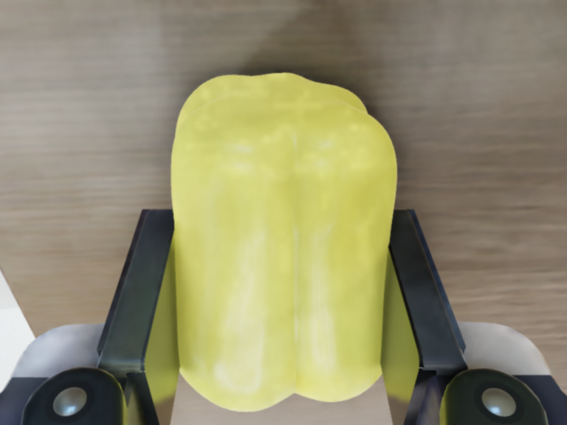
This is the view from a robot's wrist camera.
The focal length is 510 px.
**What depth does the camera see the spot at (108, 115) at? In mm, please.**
It's about 108 mm away.

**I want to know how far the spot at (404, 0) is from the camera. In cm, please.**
About 9.5 cm from the camera.

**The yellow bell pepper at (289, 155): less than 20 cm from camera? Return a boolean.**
true

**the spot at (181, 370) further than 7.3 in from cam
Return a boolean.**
false

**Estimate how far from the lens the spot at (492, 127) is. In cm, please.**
Approximately 11.1 cm.

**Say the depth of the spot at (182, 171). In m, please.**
The camera is 0.079 m from the spot at (182, 171).

